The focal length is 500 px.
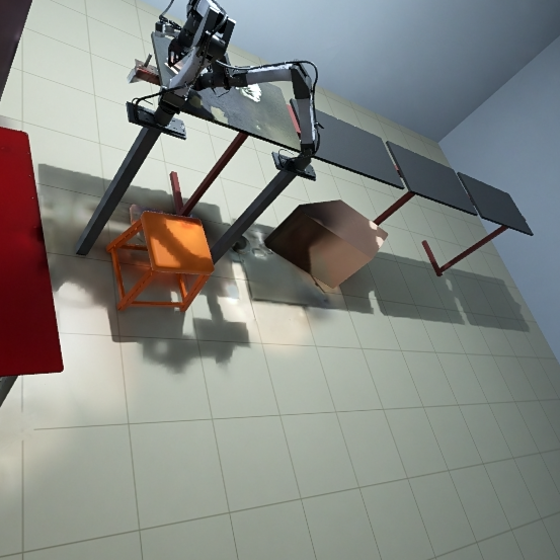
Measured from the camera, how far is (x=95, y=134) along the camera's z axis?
2.829 meters

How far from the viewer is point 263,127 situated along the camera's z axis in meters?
2.269

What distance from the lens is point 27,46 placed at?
287.8 cm

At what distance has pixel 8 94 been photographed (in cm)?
259.8

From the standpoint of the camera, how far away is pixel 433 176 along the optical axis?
10.530ft

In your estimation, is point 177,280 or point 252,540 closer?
point 252,540

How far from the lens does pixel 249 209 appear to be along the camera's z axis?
2.419 m

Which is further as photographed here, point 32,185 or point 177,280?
point 177,280

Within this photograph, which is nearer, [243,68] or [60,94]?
[243,68]

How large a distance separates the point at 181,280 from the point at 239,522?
1.166 m

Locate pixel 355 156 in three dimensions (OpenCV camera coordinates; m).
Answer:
(0.404, -0.660, 2.683)

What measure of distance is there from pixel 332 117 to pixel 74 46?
5.683 feet

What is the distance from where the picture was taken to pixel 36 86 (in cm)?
275.1

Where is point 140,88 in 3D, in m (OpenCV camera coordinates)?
(-0.930, -1.273, 3.302)

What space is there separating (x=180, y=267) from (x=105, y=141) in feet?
3.787

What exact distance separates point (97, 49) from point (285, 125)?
1680 millimetres

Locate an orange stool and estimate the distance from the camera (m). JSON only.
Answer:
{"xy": [177, 236], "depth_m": 2.250}

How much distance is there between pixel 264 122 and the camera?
2.299 meters
